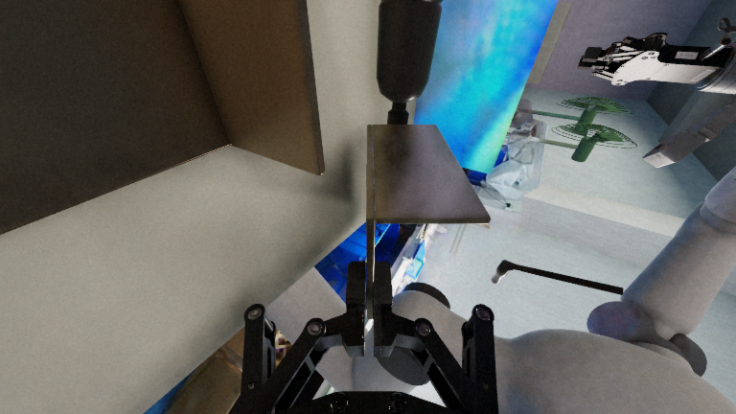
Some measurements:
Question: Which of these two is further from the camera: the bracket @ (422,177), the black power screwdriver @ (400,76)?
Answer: the black power screwdriver

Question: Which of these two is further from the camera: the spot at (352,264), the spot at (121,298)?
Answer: the spot at (352,264)

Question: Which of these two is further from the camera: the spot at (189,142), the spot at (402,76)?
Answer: the spot at (402,76)

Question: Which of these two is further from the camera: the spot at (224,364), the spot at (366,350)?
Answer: the spot at (224,364)

